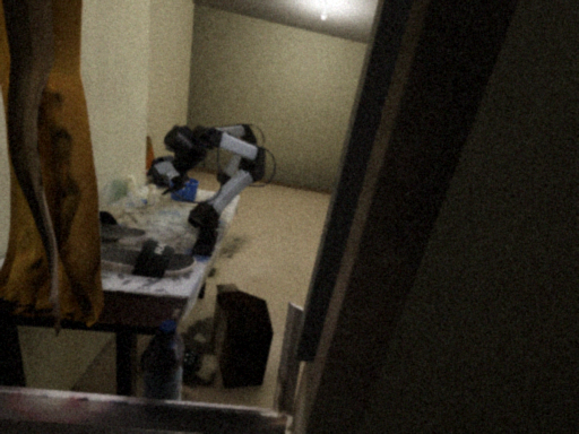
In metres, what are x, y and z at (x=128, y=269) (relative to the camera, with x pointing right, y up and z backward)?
(-0.460, -0.150, -0.793)

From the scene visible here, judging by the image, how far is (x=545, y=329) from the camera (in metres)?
0.512

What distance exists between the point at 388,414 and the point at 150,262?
69.4cm

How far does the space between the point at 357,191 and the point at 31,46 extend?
62.1cm

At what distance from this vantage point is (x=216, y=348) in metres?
1.473

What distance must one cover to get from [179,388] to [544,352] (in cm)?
76.3

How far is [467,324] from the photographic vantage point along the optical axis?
0.500 metres

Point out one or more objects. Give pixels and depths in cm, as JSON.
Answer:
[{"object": "slide sandal", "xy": [141, 265], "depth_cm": 79.0}, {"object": "clear water bottle", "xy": [163, 365], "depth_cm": 57.6}, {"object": "dark brown box", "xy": [232, 337], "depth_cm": 122.3}]

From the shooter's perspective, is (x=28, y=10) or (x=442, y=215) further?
(x=28, y=10)

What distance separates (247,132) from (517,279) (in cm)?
133.5

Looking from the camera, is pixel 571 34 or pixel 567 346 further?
pixel 567 346

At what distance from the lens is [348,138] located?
373mm

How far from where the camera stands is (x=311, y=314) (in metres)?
0.459

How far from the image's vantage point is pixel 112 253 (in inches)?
32.67

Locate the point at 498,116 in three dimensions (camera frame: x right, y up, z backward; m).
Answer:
(0.288, 0.138, -0.383)

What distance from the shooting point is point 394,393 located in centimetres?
54.8

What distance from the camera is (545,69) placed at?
1.200 ft

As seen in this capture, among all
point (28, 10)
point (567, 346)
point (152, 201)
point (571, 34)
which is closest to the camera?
point (571, 34)
